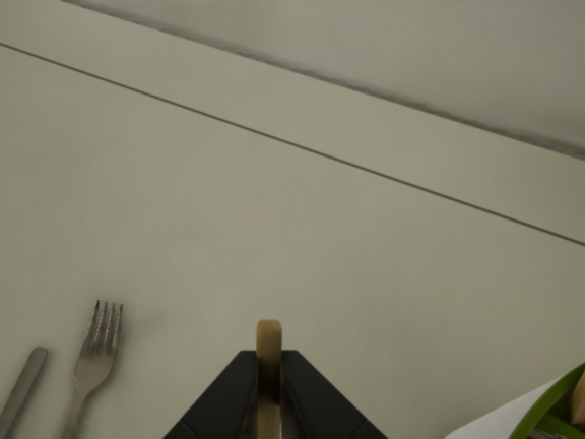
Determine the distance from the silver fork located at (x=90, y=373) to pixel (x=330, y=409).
Approx. 27.3 cm
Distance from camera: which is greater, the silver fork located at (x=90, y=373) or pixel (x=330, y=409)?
The silver fork located at (x=90, y=373)
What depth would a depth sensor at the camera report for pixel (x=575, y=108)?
Approx. 41.8 cm
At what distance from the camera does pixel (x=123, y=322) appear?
Approx. 33.3 cm
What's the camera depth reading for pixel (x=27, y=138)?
Approx. 41.3 cm
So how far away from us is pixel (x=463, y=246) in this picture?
Approx. 38.6 cm
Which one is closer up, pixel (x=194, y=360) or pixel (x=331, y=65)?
Pixel (x=194, y=360)
